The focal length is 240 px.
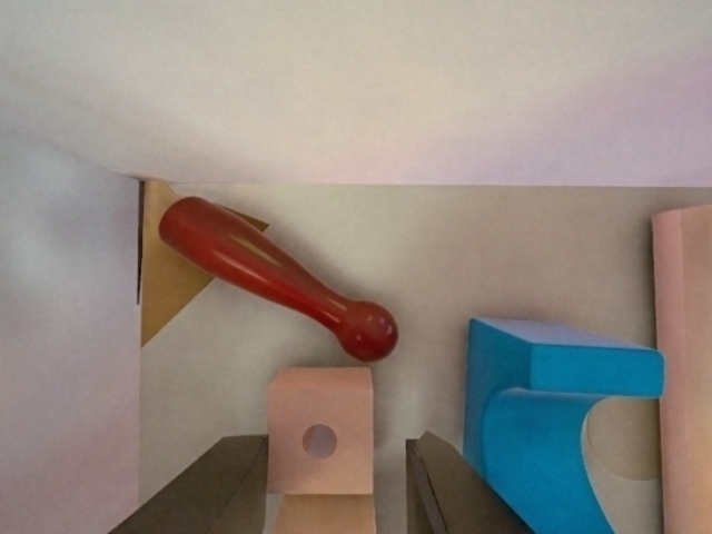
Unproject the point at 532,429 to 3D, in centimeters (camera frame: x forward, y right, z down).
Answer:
(6.7, 5.0, 4.6)

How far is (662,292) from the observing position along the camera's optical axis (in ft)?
0.242

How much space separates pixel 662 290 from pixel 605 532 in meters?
0.069

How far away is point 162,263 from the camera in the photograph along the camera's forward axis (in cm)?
8.0

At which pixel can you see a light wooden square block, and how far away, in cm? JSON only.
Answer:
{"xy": [293, 407], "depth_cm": 6.5}

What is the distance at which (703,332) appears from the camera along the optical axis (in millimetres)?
66

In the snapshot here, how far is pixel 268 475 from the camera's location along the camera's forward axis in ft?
0.213

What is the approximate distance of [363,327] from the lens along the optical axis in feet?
0.206

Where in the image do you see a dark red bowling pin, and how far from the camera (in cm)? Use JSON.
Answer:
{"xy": [297, 288], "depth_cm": 6.5}

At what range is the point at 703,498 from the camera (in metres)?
0.067

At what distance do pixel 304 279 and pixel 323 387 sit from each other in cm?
3.0

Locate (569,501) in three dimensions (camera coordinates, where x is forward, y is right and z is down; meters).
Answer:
(0.061, 0.055, 0.061)

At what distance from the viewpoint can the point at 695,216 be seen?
6.7 centimetres

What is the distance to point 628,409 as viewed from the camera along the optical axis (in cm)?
7.9

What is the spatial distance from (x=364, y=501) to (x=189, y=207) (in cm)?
10.2

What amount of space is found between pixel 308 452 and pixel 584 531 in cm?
7.0
